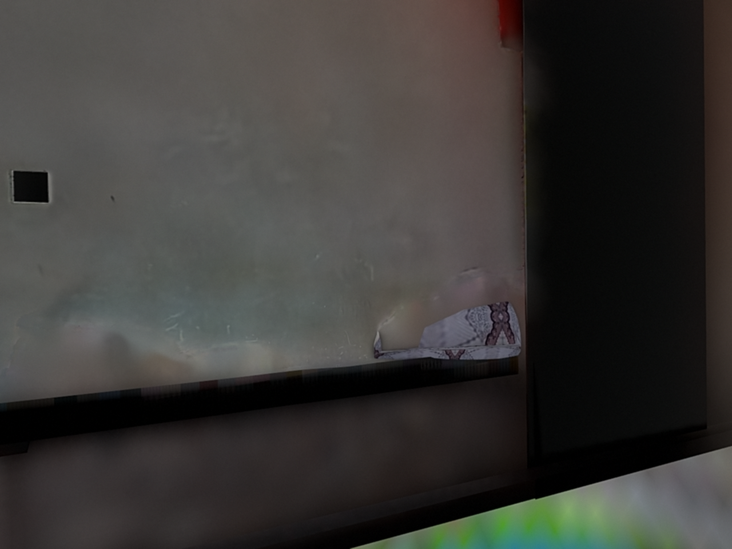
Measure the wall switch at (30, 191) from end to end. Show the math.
True size ≈ 8.4 cm
Endpoints: (30, 171), (30, 203)
Size in the image = 203 − 171 = 32 px
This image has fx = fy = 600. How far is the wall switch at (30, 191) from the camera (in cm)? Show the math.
Distance from the camera = focal length × true size ÷ size in the image = 600 × 8.4 ÷ 32 = 157.5 cm
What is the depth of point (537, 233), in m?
2.452
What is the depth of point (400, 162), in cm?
215.1
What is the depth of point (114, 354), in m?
1.706
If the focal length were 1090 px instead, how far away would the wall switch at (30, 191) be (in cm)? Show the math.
Distance from the camera = focal length × true size ÷ size in the image = 1090 × 8.4 ÷ 32 = 286.1 cm
